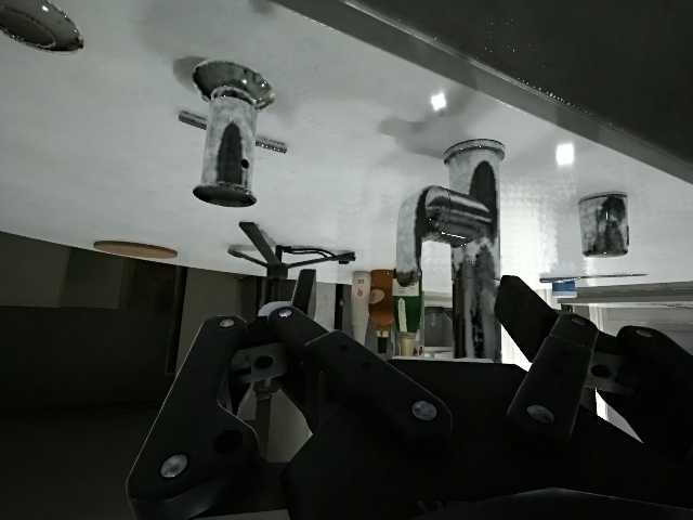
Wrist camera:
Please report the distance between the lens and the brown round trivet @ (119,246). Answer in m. About 0.767 m
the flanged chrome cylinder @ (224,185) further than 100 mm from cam Yes
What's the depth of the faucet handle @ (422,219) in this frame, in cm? About 24.5 cm
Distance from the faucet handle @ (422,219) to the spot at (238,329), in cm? About 17.5 cm
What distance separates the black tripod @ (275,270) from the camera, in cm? About 69.7 cm
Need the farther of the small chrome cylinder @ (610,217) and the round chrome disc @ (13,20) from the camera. The small chrome cylinder
